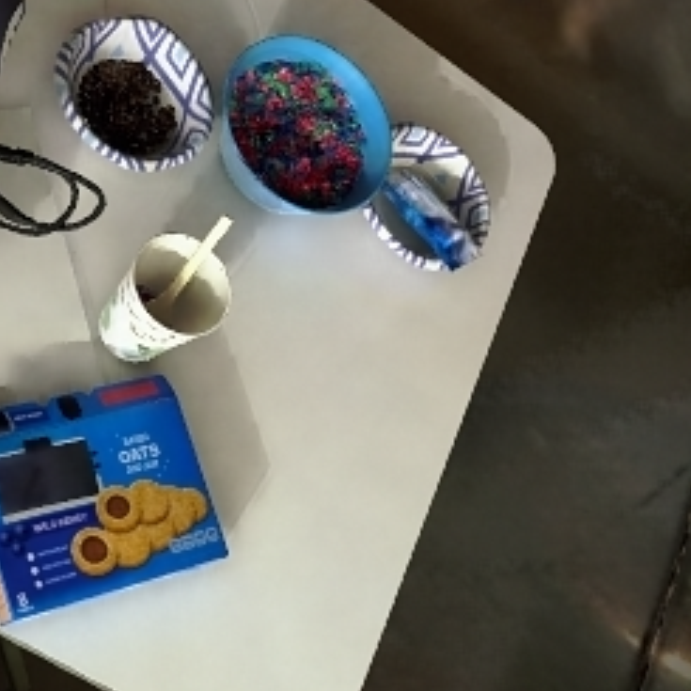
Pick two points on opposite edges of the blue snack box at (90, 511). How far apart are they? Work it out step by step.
Real size ≈ 16.7 cm
Edges: (56, 398), (114, 591)
Apparent size = √((114 - 56)² + (591 - 398)²) = 202 px
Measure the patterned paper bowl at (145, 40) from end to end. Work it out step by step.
Real size ≈ 15.1 cm
Edges: (73, 29), (197, 153)
Apparent size = √((197 - 73)² + (153 - 29)²) = 175 px
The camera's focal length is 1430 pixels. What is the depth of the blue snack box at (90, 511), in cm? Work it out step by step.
Depth = focal length × real size / apparent size = 1430 × 16.7 / 202 = 118.2 cm
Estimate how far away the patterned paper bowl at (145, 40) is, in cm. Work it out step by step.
Depth = focal length × real size / apparent size = 1430 × 15.1 / 175 = 123.4 cm
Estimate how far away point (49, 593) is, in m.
1.137
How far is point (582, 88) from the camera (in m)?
2.642
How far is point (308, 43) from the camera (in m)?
1.336
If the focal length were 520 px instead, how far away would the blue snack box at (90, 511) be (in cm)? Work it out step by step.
Depth = focal length × real size / apparent size = 520 × 16.7 / 202 = 43.0 cm
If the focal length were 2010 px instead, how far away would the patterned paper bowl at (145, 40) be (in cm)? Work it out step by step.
Depth = focal length × real size / apparent size = 2010 × 15.1 / 175 = 173.4 cm
